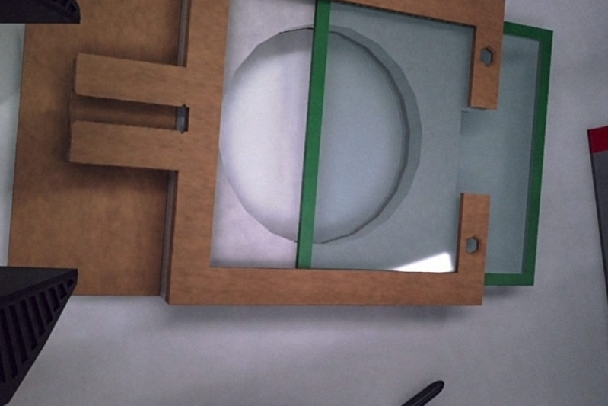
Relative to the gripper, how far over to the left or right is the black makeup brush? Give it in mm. Right 120 mm
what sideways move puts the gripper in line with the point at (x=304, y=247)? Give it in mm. Right 67 mm
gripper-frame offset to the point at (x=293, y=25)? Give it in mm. Right 62 mm / up 53 mm / forward 96 mm
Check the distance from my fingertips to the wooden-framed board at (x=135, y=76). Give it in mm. Approximately 65 mm
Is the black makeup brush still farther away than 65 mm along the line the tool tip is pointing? Yes
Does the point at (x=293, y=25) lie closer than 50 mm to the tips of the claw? No
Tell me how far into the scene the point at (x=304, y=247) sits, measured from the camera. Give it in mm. Approximately 296 mm
